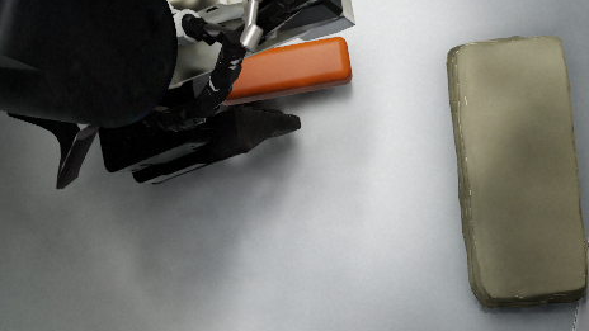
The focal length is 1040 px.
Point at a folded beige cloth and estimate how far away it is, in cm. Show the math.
Position in the image: (543, 255)
Endpoints: (503, 38), (531, 306)
Size in pixels = √((531 - 503)² + (306 - 38)²) = 269 px
Real size ≈ 13.9 cm
Depth = focal length × real size / size in pixels = 1040 × 13.9 / 269 = 53.7 cm
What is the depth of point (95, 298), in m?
0.566
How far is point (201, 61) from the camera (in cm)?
44.9
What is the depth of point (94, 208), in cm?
56.9
